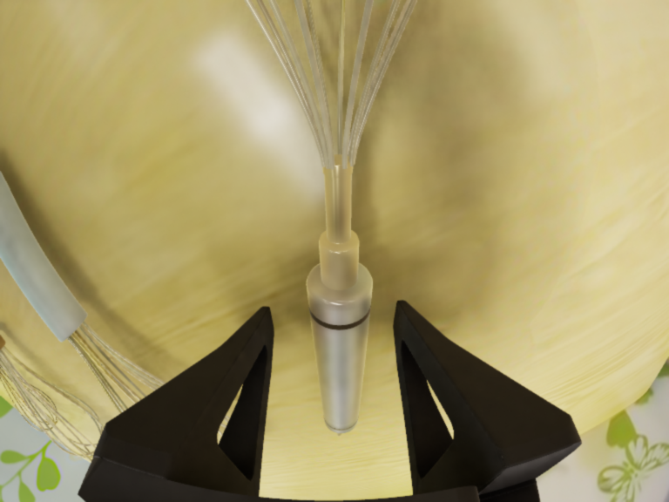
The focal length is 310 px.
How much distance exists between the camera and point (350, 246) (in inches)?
2.96

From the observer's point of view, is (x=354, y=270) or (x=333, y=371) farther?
(x=333, y=371)

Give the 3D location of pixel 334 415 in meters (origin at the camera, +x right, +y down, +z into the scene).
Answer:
(0.000, 0.077, 0.129)

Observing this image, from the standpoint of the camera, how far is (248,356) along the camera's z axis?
0.08 m

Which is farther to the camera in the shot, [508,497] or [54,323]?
[54,323]

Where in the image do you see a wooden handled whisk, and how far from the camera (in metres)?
(14,376), 0.139 metres

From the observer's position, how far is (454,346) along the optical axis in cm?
7.3

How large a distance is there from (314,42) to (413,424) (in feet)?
0.36

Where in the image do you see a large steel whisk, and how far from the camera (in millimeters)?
[334, 293], 81 millimeters

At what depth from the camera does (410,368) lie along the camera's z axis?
0.10 m

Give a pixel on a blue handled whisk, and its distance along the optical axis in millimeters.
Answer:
[69,315], 100 millimeters

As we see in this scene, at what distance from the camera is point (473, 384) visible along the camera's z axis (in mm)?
56

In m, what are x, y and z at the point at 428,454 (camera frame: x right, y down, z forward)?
(0.030, 0.064, 0.079)

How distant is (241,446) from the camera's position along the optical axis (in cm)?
8.3

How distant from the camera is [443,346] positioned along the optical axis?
0.240ft

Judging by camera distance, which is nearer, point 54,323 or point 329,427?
point 54,323

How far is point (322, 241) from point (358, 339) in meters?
0.04

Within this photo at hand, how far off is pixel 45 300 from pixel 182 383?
97 millimetres

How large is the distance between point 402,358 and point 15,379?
12.08 inches

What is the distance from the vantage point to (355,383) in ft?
0.37
